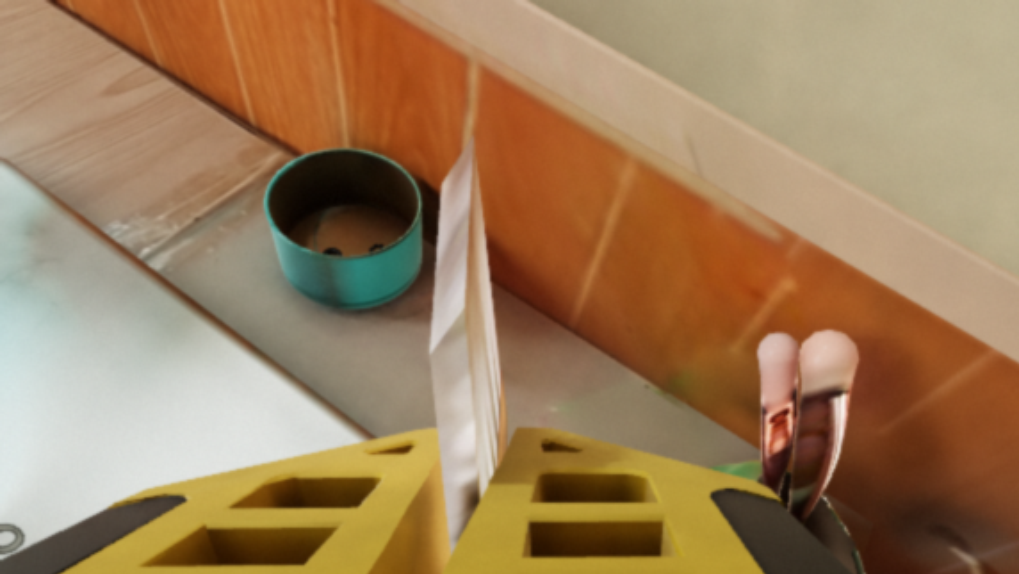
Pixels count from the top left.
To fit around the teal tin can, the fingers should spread 7.4 cm.
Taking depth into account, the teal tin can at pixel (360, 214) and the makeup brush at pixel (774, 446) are 27.5 cm apart.
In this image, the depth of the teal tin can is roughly 39.4 cm.
